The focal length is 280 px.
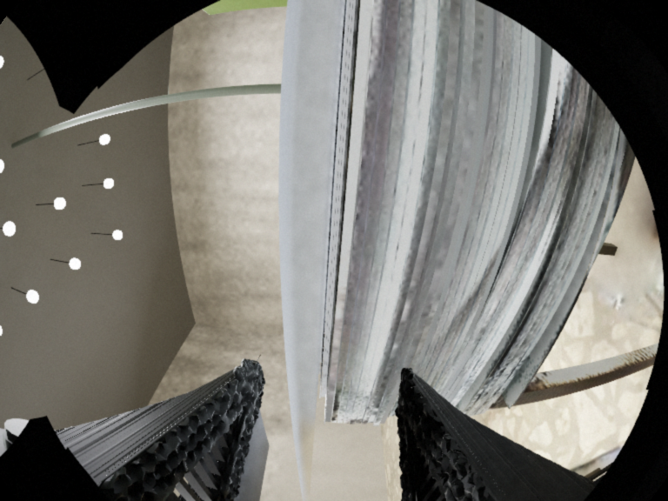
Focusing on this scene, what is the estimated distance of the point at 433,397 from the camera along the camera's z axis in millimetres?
67

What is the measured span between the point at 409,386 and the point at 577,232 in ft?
0.416

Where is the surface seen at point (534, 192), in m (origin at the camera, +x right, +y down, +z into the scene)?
(0.095, -0.027, 0.106)

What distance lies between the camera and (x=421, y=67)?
86 millimetres

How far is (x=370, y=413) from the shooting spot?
193 mm

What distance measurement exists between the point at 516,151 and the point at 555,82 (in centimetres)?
4.0

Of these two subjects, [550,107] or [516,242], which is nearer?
[550,107]

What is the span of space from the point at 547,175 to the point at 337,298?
12.3cm

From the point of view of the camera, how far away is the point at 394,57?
8.6 centimetres

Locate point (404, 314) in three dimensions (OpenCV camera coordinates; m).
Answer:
(0.038, 0.034, 0.144)

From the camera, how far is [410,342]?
0.150 m

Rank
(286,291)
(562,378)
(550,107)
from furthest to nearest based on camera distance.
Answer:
(562,378) → (550,107) → (286,291)

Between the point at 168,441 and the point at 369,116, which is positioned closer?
the point at 168,441

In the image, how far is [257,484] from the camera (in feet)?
0.421

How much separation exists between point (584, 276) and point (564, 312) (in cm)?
2.9

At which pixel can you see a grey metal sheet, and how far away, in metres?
(291,194), 0.022 metres

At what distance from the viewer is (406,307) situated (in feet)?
0.464

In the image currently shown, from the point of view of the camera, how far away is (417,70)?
87 mm
